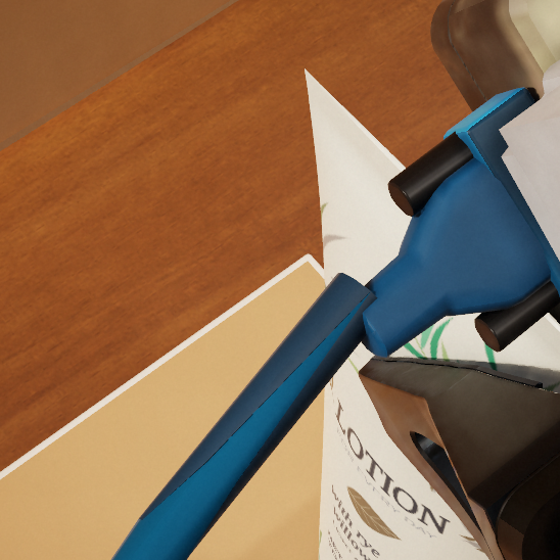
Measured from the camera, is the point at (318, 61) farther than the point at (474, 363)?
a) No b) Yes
b) Yes
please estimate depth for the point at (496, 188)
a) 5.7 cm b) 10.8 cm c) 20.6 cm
c) 20.6 cm
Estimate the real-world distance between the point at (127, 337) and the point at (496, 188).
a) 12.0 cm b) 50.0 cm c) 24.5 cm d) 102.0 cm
b) 50.0 cm
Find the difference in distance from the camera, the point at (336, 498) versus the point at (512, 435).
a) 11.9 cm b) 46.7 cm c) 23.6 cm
a) 11.9 cm
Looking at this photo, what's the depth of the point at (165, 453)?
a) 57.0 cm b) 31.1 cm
a) 57.0 cm
